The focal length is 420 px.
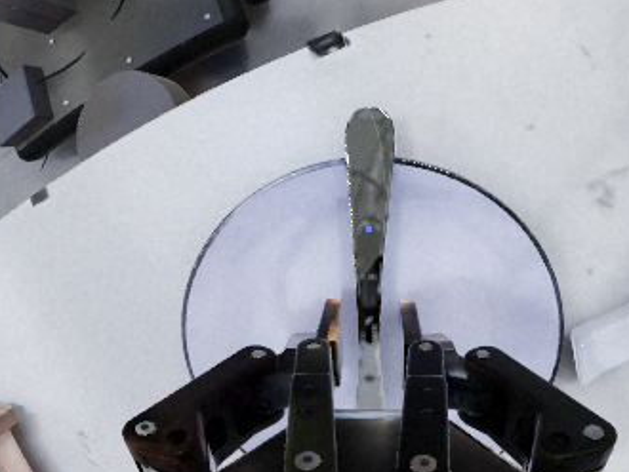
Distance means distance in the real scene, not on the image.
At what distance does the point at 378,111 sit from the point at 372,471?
126mm

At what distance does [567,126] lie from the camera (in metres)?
0.18

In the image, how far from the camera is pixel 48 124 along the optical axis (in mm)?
660

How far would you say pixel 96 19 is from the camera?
0.61 metres

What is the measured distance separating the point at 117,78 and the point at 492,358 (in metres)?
0.65

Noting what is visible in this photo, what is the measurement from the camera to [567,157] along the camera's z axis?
7.20 inches

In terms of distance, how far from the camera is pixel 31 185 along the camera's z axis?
0.85 meters

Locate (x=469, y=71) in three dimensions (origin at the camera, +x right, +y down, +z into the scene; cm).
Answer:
(7.3, -8.0, 18.3)

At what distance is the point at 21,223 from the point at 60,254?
0.130ft

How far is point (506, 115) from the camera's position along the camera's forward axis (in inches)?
7.25

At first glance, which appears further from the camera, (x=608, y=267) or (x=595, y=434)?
(x=608, y=267)

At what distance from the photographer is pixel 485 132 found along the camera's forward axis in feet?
0.61

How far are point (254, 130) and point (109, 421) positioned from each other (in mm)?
227

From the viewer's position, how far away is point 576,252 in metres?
0.19

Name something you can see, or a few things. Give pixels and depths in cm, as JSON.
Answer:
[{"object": "table knife", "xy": [368, 227], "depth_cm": 16.6}]

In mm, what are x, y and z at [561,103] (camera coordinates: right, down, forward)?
(121, -68, 178)

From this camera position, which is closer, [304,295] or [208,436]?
[208,436]

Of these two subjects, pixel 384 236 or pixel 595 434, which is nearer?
pixel 595 434
